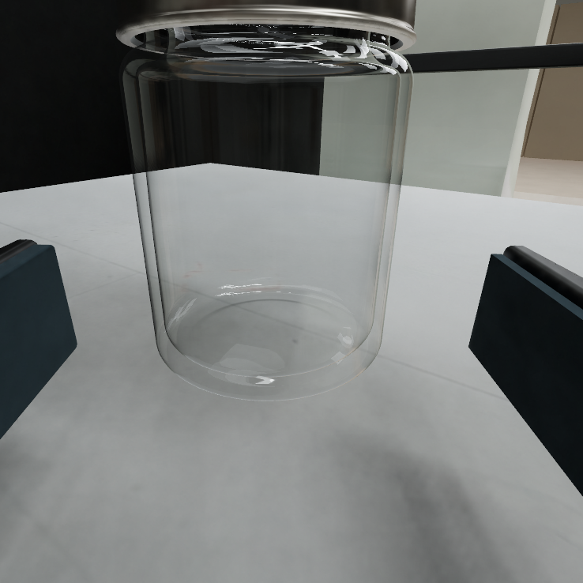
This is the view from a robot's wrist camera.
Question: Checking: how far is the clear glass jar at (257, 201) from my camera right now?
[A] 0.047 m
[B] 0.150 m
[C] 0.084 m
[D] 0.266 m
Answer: C

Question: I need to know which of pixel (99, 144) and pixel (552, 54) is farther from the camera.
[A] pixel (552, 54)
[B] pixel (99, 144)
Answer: B

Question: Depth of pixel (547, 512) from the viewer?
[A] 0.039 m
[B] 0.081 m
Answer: B

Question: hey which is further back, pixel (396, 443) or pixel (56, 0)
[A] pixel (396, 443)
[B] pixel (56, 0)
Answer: B

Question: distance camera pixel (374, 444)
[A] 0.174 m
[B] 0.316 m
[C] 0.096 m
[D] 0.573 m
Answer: C

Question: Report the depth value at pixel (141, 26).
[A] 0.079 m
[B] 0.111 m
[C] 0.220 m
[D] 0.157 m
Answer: A

